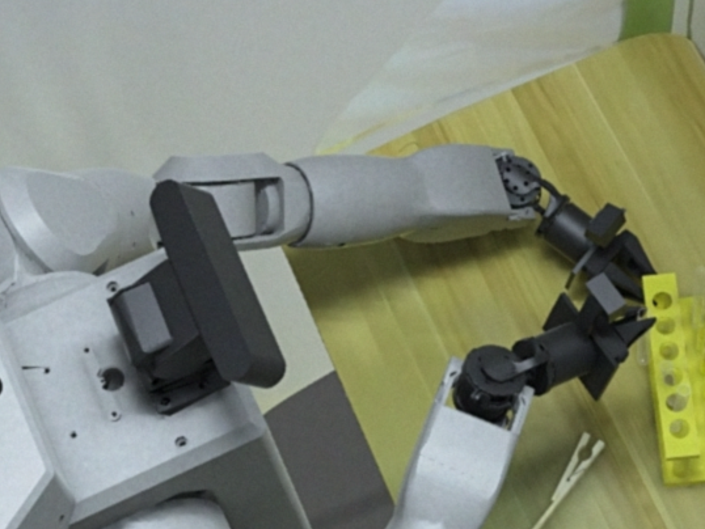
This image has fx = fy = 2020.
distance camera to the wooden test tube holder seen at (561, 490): 2.34 m.
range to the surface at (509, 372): 2.04 m.
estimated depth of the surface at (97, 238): 1.81 m.
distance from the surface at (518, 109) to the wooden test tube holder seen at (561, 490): 0.52 m.
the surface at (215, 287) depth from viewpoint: 1.49 m.
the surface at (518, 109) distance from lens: 2.57 m.
